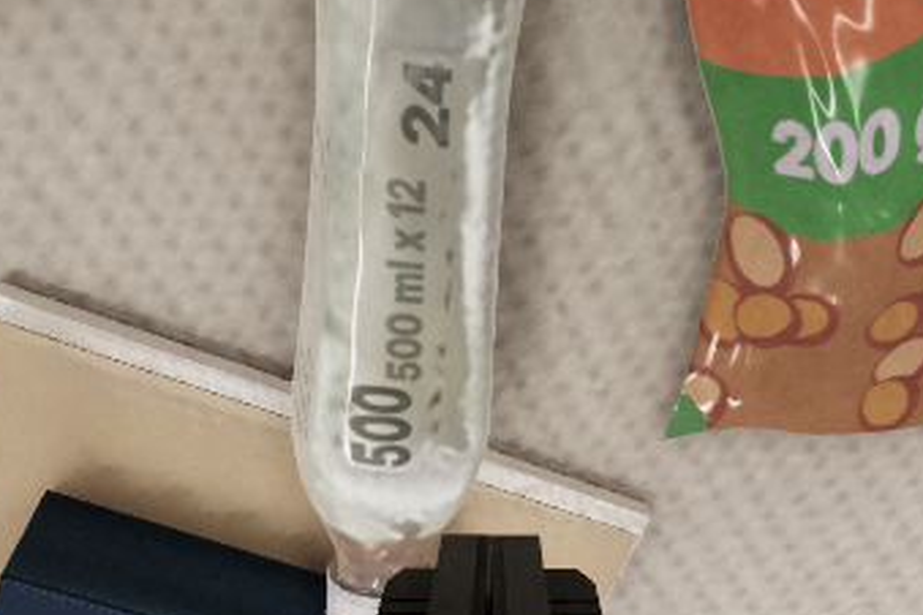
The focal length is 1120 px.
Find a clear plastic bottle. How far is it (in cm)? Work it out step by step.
Location: (412, 88)
Opposite edges: (313, 131), (506, 144)
Apparent size = √((506 - 313)² + (144 - 131)²) = 193 px
True size ≈ 4.8 cm
Distance from the camera = focal length × true size / apparent size = 1120 × 4.8 / 193 = 27.9 cm
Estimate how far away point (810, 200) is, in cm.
29.3
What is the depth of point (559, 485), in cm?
35.4
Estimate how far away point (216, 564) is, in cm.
34.0
